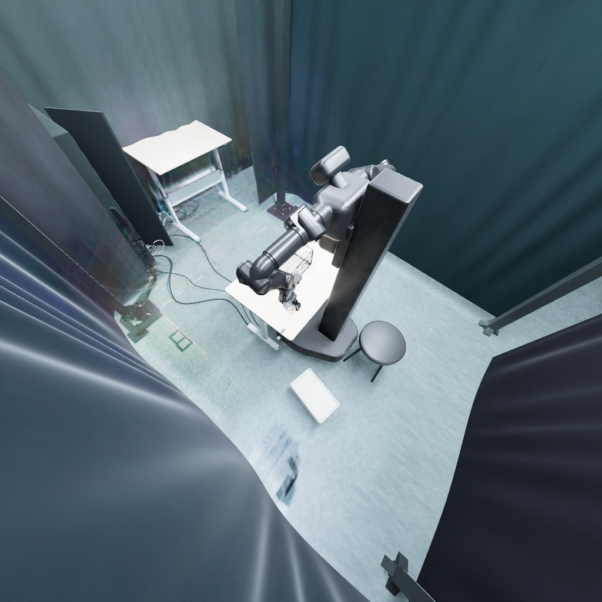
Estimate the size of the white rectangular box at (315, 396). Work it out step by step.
Physical size ≈ 35.0 cm
Opposite edges: (298, 376), (330, 414)
Size in pixels = √((330 − 298)² + (414 − 376)²) = 50 px
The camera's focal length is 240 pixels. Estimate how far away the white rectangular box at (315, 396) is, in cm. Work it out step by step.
Depth = focal length × physical size / size in pixels = 240 × 35.0 / 50 = 168.0 cm
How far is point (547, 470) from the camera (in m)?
1.178
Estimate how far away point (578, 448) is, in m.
1.122
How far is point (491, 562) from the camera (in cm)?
115.1
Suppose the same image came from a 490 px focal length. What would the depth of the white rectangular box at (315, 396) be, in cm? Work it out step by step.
Depth = focal length × physical size / size in pixels = 490 × 35.0 / 50 = 343.0 cm
